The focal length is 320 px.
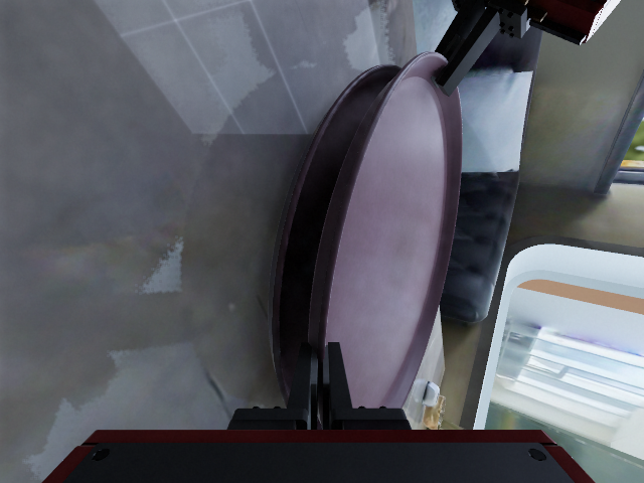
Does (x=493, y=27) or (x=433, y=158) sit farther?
(x=433, y=158)

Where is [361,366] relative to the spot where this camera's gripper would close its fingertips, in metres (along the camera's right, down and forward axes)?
(0.034, 0.034, 0.085)

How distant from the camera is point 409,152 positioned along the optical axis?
27.3 centimetres

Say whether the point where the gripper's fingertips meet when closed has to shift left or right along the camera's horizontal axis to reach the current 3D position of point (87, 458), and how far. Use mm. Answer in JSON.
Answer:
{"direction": "left", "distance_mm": 68}

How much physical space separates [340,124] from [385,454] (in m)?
0.211

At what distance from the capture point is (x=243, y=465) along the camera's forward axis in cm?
9.1

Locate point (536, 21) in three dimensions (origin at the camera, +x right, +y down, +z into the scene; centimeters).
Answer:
(16.6, -17.0, 24.8)

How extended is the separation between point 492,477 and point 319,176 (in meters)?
0.187

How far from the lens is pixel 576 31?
0.774ft

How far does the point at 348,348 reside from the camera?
0.236m

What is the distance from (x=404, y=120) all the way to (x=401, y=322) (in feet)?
0.707

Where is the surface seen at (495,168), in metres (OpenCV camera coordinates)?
(0.636, -0.267, 1.174)

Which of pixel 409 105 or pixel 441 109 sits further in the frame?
pixel 441 109

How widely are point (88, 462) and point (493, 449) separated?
11.9 centimetres

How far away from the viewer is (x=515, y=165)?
1172mm

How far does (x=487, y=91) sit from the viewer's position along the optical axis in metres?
0.992

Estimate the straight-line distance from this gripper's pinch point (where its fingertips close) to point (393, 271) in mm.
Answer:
140

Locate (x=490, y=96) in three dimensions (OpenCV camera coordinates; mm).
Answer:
(523, -452, 996)

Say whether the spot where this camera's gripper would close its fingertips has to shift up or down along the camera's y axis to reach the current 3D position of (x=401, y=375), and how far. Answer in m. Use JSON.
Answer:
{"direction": "down", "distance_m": 0.092}

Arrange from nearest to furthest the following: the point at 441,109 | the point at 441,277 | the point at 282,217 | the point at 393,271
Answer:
the point at 282,217 → the point at 393,271 → the point at 441,109 → the point at 441,277

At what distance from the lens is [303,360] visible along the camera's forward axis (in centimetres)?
16.1

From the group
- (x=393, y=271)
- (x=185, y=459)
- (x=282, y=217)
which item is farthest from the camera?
(x=393, y=271)

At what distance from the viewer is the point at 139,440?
3.95 inches

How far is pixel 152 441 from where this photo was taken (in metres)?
0.100

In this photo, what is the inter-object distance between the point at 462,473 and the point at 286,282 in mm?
149

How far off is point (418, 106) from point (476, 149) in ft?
3.188

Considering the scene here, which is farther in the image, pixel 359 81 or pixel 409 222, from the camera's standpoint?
pixel 409 222
